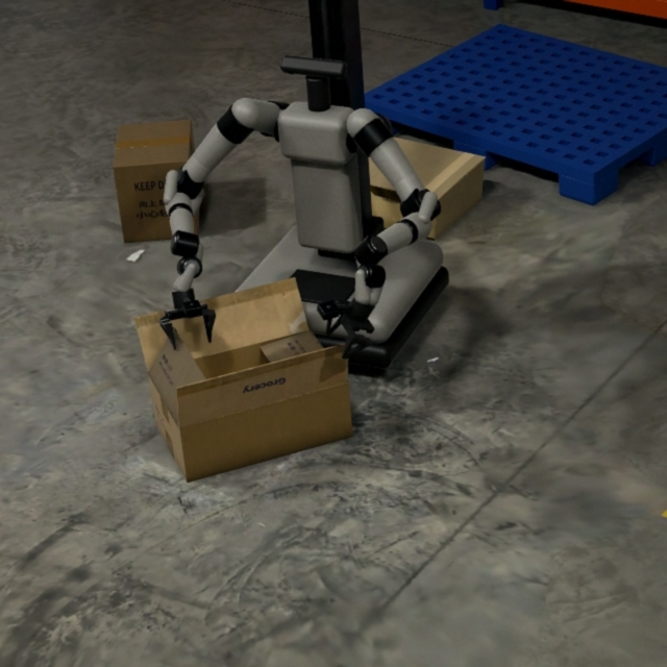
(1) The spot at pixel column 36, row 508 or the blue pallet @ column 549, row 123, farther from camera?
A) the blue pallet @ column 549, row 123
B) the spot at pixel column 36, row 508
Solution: A
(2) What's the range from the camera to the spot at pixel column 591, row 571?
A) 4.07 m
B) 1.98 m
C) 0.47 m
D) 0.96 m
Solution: A
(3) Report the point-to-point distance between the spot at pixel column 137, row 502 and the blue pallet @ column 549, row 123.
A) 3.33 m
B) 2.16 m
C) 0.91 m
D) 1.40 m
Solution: B
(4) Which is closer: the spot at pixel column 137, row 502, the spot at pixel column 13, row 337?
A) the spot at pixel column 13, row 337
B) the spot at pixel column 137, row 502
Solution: B
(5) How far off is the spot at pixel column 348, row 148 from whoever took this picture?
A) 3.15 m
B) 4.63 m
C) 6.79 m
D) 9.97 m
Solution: B
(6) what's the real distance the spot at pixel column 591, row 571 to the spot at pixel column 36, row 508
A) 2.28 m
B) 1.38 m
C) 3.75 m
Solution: B
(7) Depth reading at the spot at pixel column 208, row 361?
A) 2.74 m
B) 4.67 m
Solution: B
